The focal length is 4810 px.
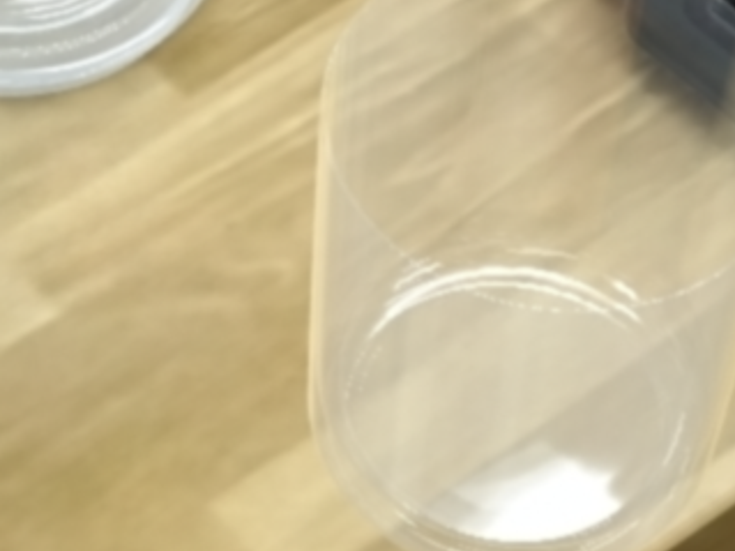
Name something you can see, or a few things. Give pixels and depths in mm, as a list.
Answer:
- clear container (510,416): 877 mm

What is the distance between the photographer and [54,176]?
98.0cm

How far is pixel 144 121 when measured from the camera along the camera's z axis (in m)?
0.991

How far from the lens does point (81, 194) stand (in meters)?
0.978

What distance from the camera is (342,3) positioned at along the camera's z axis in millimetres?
1014

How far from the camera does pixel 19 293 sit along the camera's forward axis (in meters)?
0.962

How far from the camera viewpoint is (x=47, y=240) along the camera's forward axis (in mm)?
970

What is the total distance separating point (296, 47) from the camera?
1.006m

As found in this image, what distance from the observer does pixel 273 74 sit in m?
1.001
